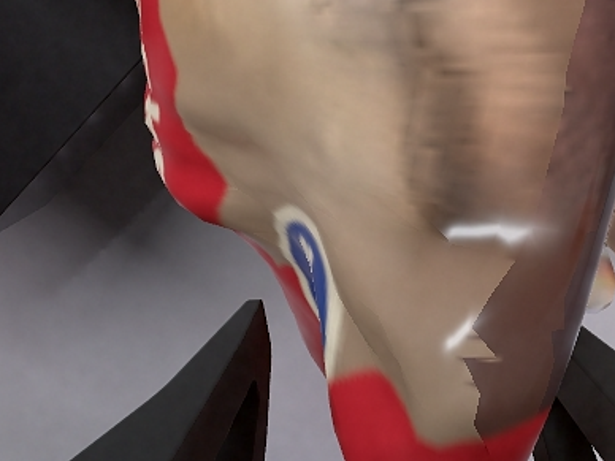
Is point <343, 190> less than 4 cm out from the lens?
no
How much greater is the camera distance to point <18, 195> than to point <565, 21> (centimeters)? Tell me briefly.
How much farther point <18, 195> is than point <565, 21> from the camera: 78.9 cm.
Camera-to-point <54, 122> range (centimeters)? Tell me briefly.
The z-distance from the camera to point <54, 122> is 80.3 cm.
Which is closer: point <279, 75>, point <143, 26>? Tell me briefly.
The nearer to the camera, of point <279, 75> and point <143, 26>, is point <279, 75>.
